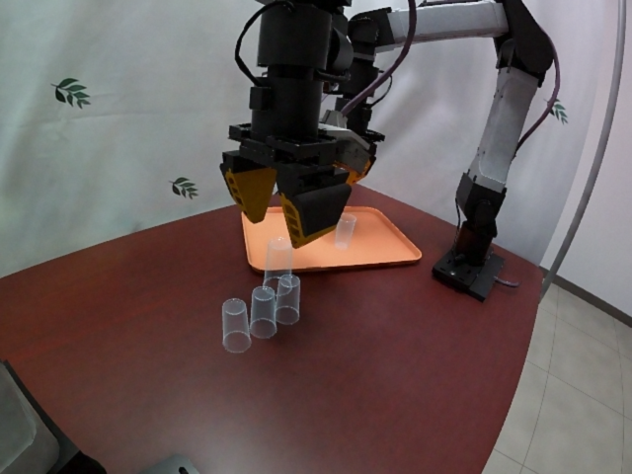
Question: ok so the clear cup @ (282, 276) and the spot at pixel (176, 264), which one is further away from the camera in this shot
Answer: That would be the spot at pixel (176, 264).

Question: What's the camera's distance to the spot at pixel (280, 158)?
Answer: Estimated at 21.6 cm.

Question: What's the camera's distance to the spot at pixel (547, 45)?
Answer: Around 28.3 cm.

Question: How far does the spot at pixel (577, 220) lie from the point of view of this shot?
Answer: It's 53.2 cm away.

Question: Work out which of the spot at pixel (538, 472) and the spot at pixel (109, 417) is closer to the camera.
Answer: Looks like the spot at pixel (109, 417).

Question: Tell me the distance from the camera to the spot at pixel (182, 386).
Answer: It's about 24.8 cm away.

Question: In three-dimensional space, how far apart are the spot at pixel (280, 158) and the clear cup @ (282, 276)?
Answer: approx 12.9 cm

